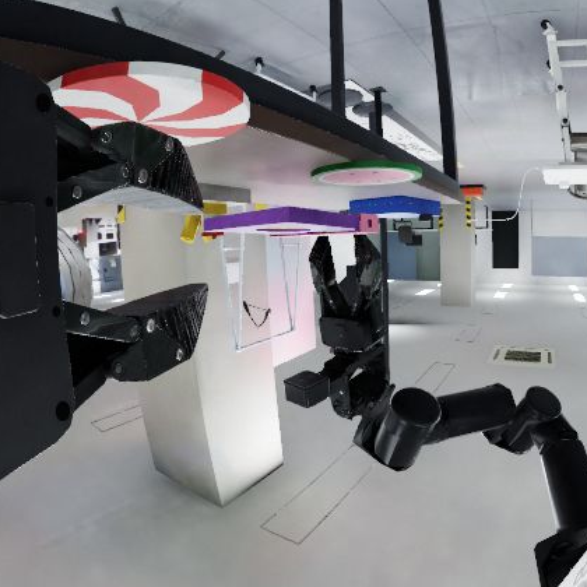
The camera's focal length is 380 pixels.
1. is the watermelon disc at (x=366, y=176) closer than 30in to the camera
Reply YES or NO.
YES
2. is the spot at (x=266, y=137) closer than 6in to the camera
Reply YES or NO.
NO
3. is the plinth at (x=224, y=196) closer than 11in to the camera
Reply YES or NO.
NO
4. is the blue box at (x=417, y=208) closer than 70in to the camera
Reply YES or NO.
YES
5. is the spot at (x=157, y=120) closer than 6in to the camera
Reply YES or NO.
NO
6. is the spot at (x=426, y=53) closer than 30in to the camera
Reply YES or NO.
NO
